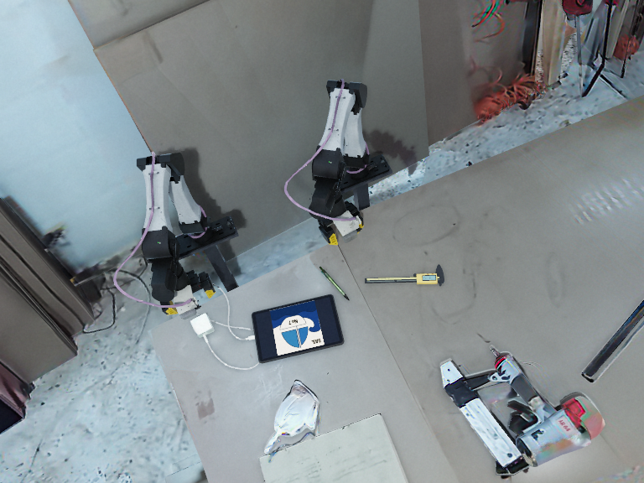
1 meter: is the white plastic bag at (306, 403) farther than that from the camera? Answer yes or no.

yes

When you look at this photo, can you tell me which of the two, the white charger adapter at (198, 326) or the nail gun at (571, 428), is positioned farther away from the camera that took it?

the white charger adapter

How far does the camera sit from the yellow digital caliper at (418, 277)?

1.83 meters

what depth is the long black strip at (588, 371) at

1.64 meters

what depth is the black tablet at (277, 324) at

1.81 meters

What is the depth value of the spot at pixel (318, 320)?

1.80 meters

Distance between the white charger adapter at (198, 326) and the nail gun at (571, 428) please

1.04 meters

